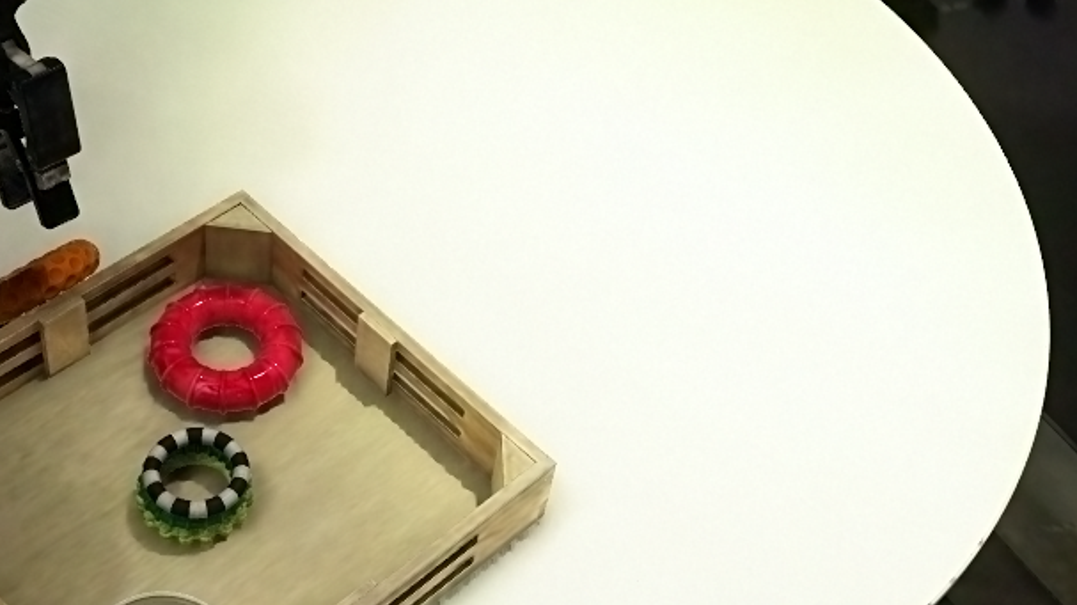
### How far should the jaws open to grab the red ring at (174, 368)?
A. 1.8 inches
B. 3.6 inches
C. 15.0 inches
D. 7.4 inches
B

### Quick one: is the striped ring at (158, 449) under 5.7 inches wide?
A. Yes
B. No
A

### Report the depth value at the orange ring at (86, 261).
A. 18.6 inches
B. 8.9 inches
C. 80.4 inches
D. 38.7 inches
D

